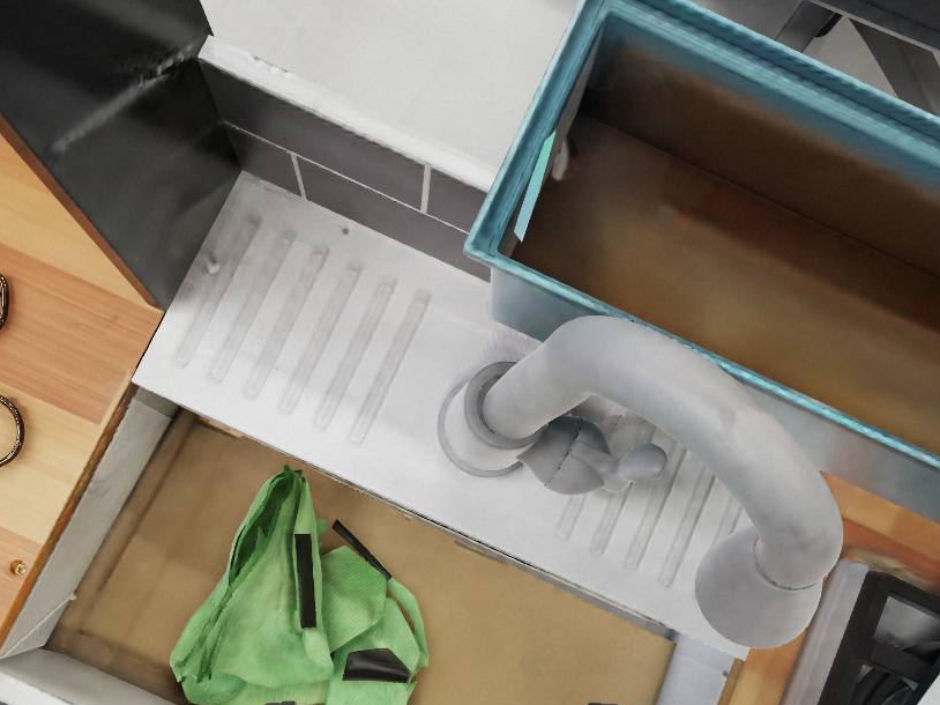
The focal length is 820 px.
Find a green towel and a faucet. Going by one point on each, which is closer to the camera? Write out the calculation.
Green towel: at (356, 638), depth ≈ 46.3 cm
Faucet: at (754, 609), depth ≈ 24.1 cm
Compare the depths: 24.1 < 46.3
Answer: faucet
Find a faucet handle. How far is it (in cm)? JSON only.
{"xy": [573, 474], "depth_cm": 34.0}
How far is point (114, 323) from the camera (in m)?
0.395
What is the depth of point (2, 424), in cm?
38.5
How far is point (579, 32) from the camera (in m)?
0.253
